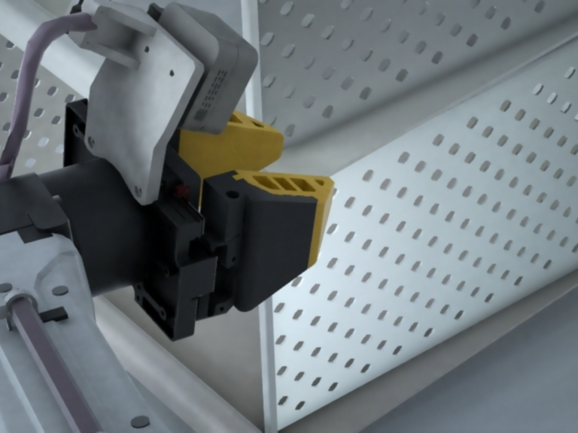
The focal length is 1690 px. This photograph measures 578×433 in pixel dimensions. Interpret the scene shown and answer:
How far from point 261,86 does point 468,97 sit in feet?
0.449

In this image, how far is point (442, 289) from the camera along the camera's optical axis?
3.512ft

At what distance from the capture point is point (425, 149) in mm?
980

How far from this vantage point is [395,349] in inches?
43.30

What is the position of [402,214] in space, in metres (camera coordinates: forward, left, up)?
(1.002, -0.067, 0.001)

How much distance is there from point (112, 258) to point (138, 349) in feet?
1.267

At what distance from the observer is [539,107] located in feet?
3.359

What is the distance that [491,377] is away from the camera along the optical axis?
113.8 centimetres

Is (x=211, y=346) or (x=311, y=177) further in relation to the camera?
(x=211, y=346)

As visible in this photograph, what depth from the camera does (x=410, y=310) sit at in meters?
1.062

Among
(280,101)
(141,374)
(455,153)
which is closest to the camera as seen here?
(280,101)

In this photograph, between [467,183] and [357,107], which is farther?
[467,183]

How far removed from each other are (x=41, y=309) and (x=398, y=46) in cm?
43.2

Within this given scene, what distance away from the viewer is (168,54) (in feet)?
2.231

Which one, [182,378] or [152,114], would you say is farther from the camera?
[182,378]

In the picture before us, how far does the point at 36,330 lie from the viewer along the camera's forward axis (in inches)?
19.80

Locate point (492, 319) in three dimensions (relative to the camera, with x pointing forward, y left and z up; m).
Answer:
(1.119, -0.135, -0.068)

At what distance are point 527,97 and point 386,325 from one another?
16.8cm

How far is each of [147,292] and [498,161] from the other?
1.187ft

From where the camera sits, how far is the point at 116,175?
2.333ft

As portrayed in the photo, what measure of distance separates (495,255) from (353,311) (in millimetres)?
115

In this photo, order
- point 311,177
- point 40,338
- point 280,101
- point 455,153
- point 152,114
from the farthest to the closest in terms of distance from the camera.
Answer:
point 455,153, point 280,101, point 311,177, point 152,114, point 40,338

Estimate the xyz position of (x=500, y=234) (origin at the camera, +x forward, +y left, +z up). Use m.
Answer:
(1.075, -0.135, -0.012)
